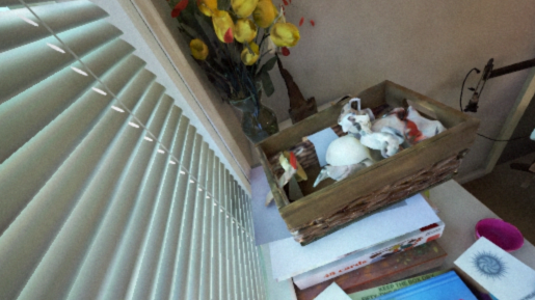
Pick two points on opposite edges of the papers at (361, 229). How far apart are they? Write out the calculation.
Physical size ≈ 28.3 cm
Edge pixels: (271, 261), (430, 205)
Apparent size = √((430 − 271)² + (261 − 205)²) = 169 px
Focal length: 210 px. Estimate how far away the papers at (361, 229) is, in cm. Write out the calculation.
Depth = focal length × physical size / apparent size = 210 × 28.3 / 169 = 35.2 cm
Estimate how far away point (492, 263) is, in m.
0.26
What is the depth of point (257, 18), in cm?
43.1
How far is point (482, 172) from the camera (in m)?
1.46
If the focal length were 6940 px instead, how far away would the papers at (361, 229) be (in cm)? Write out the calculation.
Depth = focal length × physical size / apparent size = 6940 × 28.3 / 169 = 1162.1 cm
